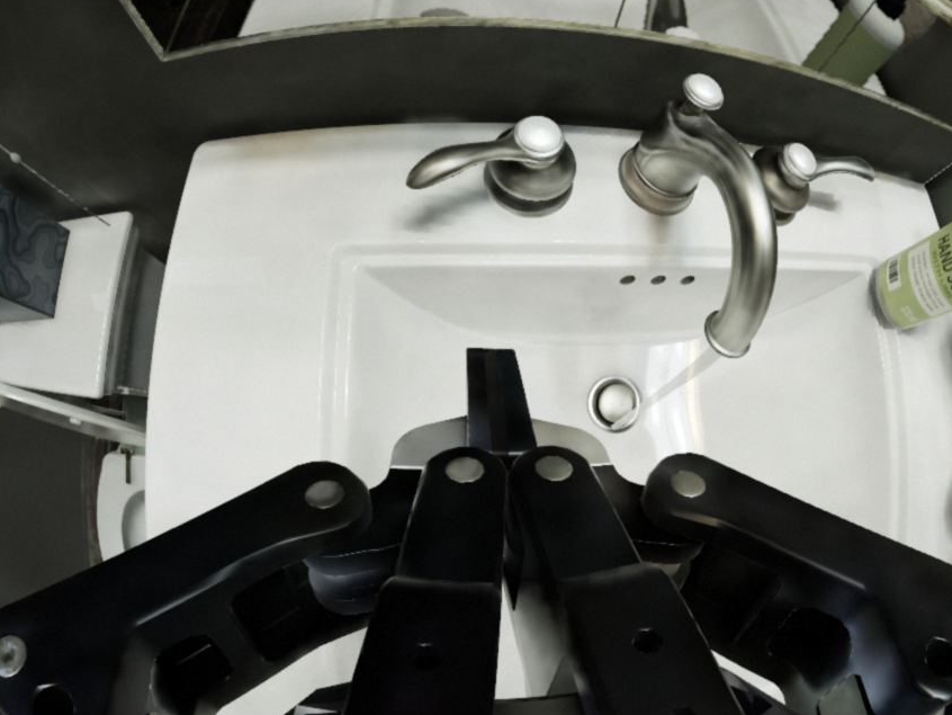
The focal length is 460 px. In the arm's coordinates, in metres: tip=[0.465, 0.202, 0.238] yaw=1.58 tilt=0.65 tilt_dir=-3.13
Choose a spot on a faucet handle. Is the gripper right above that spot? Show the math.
Faucet handle: at (540, 145)
Going straight down, the gripper lands at: (469, 421)
Gap right in the picture ≈ 0.041 m
Gap up in the picture ≈ 0.151 m
Picture right, in the arm's axes = (cos(yaw), sin(yaw)) = (cos(1.58), sin(1.58)) = (-0.009, 1.000)
Picture up, in the arm's axes = (-sin(yaw), cos(yaw)) = (-1.000, -0.009)
Move = gap right * picture right + gap up * picture up = 0.041 * (-0.009, 1.000) + 0.151 * (-1.000, -0.009) = (-0.151, 0.040) m
Goal = tip + move = (0.465, 0.202) + (-0.151, 0.040) = (0.314, 0.242) m
Distance to move = sqrt((-0.151)^2 + 0.040^2) = 0.156 m
Lined up (within 0.02 m)? 0.156 >= 0.02, so no
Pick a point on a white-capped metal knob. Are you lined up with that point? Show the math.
White-capped metal knob: at (699, 86)
Going straight down, the gripper lands at: (469, 421)
Gap right in the picture ≈ 0.135 m
Gap up in the picture ≈ 0.172 m
Picture right, in the arm's axes = (cos(yaw), sin(yaw)) = (cos(1.58), sin(1.58)) = (-0.009, 1.000)
Picture up, in the arm's axes = (-sin(yaw), cos(yaw)) = (-1.000, -0.009)
Move = gap right * picture right + gap up * picture up = 0.135 * (-0.009, 1.000) + 0.172 * (-1.000, -0.009) = (-0.173, 0.133) m
Goal = tip + move = (0.465, 0.202) + (-0.173, 0.133) = (0.292, 0.335) m
Distance to move = sqrt((-0.173)^2 + 0.133^2) = 0.218 m
Lined up (within 0.02 m)? 0.218 >= 0.02, so no
